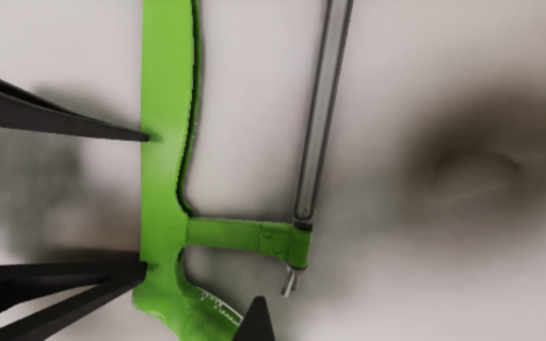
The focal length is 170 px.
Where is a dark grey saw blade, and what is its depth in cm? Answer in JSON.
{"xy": [316, 117], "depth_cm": 8.2}
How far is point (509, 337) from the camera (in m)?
0.122
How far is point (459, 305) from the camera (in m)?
0.119
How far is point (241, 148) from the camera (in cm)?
10.4
